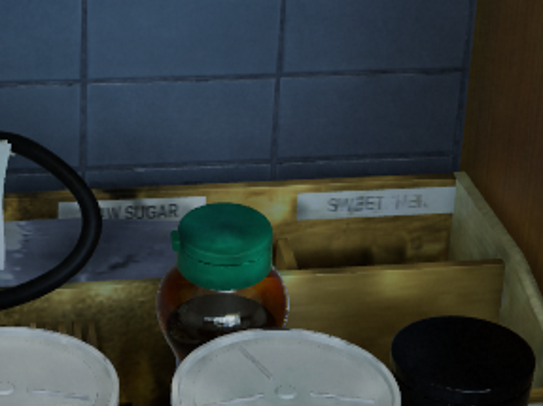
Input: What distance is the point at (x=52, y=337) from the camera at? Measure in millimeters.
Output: Roughly 592 mm.
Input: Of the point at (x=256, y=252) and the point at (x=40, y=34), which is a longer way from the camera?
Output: Farther: the point at (x=40, y=34)
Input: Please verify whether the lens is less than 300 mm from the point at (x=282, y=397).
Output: No
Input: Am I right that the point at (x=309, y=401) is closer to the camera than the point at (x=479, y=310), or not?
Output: Yes
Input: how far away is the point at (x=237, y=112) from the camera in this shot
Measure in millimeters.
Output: Looks like 826 mm.
